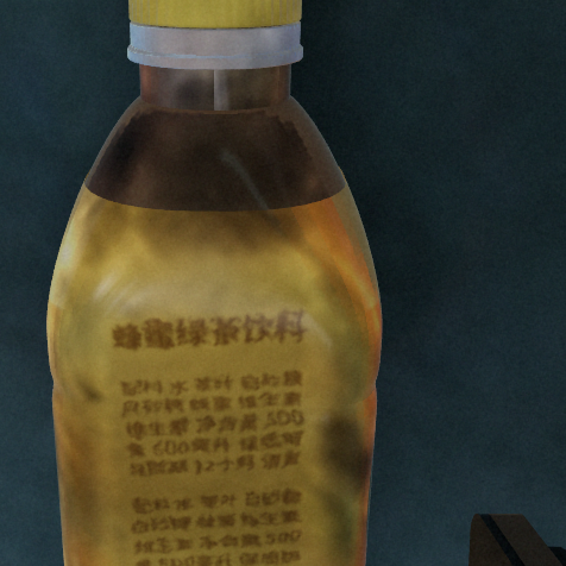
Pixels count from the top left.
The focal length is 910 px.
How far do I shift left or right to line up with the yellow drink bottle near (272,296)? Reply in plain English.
For the yellow drink bottle near (272,296): 9 mm to the right.
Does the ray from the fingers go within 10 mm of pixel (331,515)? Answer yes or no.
No.
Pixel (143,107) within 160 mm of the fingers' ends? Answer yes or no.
Yes.
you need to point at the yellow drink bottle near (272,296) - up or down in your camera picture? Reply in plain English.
It has to go up to point at the yellow drink bottle near (272,296).
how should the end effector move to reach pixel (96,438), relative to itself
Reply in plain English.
Roughly 21 mm to the left, 16 mm up and 12 mm forward.
